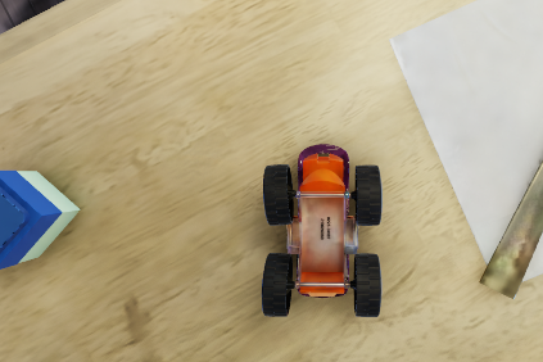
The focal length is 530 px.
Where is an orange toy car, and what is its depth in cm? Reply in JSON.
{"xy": [321, 274], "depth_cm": 25.3}
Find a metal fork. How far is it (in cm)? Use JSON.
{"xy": [503, 276], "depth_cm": 26.9}
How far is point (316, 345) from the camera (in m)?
0.268
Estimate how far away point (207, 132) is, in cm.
28.1
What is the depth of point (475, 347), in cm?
26.9
